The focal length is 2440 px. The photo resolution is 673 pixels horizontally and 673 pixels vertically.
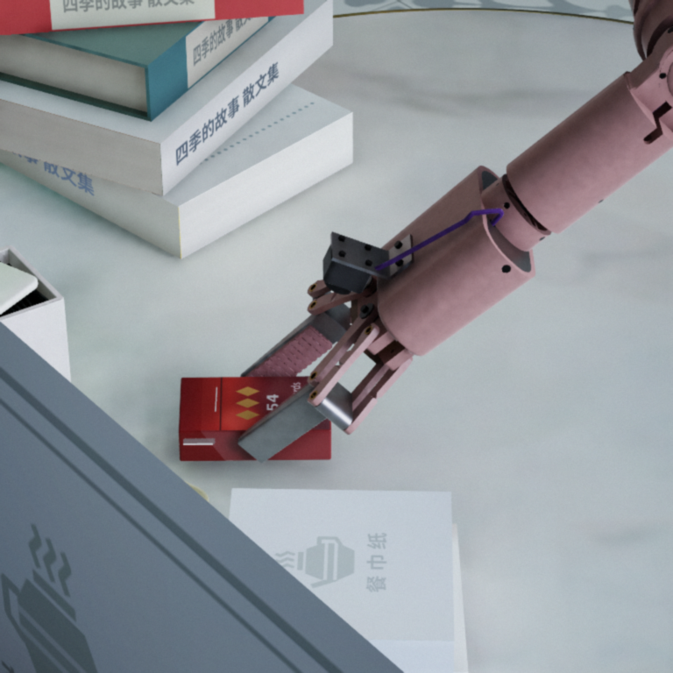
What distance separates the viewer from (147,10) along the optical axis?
161.4 cm

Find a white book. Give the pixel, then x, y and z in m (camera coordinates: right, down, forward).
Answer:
(258, 173), at (-0.053, -0.109, 1.637)

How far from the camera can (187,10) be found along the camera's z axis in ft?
5.306

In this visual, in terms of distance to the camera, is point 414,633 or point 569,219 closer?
point 414,633

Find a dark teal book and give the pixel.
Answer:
(137,82)

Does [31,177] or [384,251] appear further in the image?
[31,177]

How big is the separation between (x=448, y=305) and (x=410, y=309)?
0.070ft

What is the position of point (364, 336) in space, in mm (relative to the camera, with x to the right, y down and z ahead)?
(16, 0, 1355)

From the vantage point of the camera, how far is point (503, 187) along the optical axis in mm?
1337

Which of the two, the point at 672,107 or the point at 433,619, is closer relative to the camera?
the point at 433,619

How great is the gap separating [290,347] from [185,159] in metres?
0.228

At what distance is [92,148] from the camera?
63.30 inches

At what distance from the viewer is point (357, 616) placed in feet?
4.030

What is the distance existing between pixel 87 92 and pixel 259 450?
338 millimetres

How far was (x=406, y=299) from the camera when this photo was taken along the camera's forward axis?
1342 mm

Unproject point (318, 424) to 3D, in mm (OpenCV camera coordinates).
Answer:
(-10, 51, 1408)

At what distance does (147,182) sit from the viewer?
160.0cm

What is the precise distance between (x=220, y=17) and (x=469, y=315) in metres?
0.378

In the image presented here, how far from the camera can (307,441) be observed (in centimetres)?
140.8
